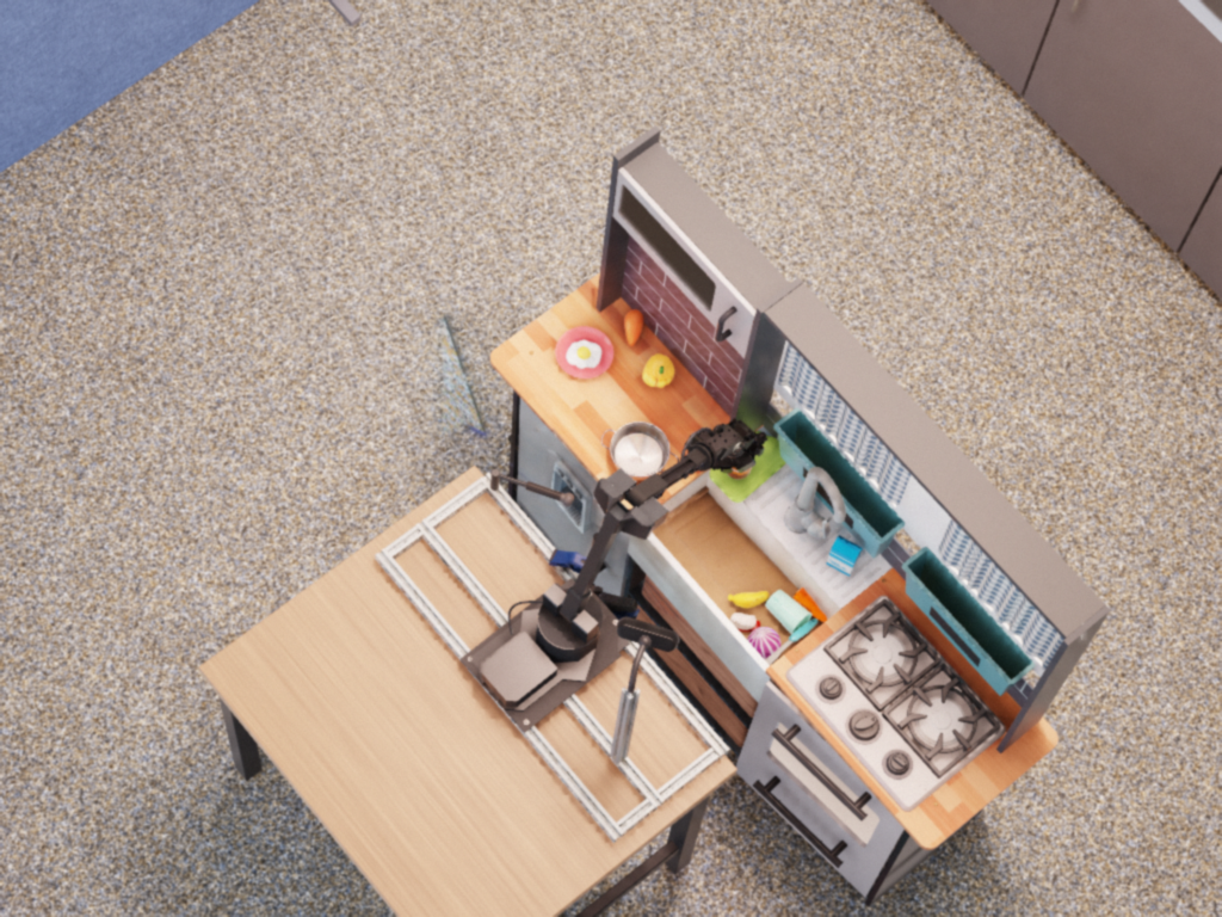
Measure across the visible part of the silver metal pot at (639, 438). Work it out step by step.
True size ≈ 9.8 cm
Edges: (613, 462), (664, 434)
Size in pixels = √((664 − 613)² + (462 − 434)²) = 58 px
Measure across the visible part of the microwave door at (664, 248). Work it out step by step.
True size ≈ 31.2 cm
Edges: (615, 195), (749, 339)
Size in pixels = √((749 − 615)² + (339 − 195)²) = 197 px
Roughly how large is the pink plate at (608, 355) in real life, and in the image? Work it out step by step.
True size ≈ 9.6 cm
Edges: (555, 352), (613, 352)
Size in pixels = 613 − 555 = 58 px
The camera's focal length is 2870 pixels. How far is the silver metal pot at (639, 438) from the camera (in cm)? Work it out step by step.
Distance = focal length × true size ÷ size in pixels = 2870 × 9.8 ÷ 58 = 484.9 cm
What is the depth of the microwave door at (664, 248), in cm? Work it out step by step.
Distance = focal length × true size ÷ size in pixels = 2870 × 31.2 ÷ 197 = 454.5 cm
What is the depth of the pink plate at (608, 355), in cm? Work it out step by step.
Distance = focal length × true size ÷ size in pixels = 2870 × 9.6 ÷ 58 = 475.0 cm
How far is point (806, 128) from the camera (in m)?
5.55
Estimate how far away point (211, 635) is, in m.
5.08
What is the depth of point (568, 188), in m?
5.47
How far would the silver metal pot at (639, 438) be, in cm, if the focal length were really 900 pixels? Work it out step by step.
Distance = focal length × true size ÷ size in pixels = 900 × 9.8 ÷ 58 = 152.1 cm
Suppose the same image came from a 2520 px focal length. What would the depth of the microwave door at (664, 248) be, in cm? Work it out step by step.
Distance = focal length × true size ÷ size in pixels = 2520 × 31.2 ÷ 197 = 399.1 cm
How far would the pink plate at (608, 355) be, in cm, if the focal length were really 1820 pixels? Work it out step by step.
Distance = focal length × true size ÷ size in pixels = 1820 × 9.6 ÷ 58 = 301.2 cm
